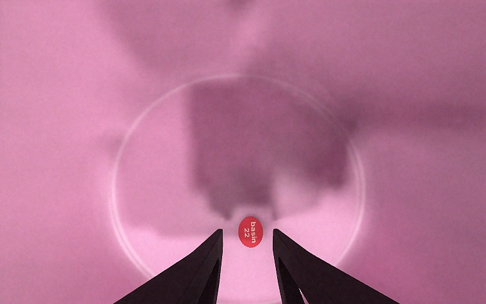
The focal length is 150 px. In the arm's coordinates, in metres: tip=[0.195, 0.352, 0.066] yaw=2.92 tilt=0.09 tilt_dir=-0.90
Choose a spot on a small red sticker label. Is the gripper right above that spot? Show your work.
Small red sticker label: pixel (253, 233)
Going straight down, the gripper lands at: (248, 224)
Gap right in the picture ≈ 0.004 m
Gap up in the picture ≈ -0.007 m
Picture right, in the arm's axes = (cos(yaw), sin(yaw)) = (cos(2.92), sin(2.92)) = (-0.976, 0.220)
Picture up, in the arm's axes = (-sin(yaw), cos(yaw)) = (-0.220, -0.976)
Move = gap right × picture right + gap up × picture up = 0.004 × (-0.976, 0.220) + (-0.007) × (-0.220, -0.976) = (-0.002, 0.008) m
New position = tip + move = (0.195, 0.352) + (-0.002, 0.008) = (0.193, 0.360) m
Length of the move = √((-0.002)² + 0.008²) = 0.008 m
Lined up (within 0.02 m)? 0.008 < 0.02, so yes
